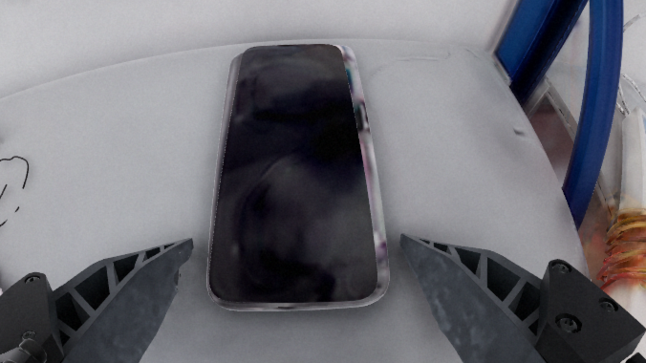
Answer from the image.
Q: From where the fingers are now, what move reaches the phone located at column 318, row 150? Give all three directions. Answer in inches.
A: right: 0.4 inches, up: 1.2 inches, forward: 1.1 inches
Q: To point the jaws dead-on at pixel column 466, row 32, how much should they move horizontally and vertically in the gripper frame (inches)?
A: right: 5.0 inches, up: 4.3 inches
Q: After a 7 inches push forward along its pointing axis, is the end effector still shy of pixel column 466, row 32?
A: no
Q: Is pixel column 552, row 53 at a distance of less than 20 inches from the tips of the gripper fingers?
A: yes
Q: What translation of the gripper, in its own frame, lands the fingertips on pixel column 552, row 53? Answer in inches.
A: right: 7.6 inches, up: 4.1 inches, forward: 3.0 inches
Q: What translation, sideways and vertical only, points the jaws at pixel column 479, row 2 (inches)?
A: right: 5.0 inches, up: 5.1 inches
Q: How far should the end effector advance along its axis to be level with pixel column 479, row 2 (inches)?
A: around 3.4 inches
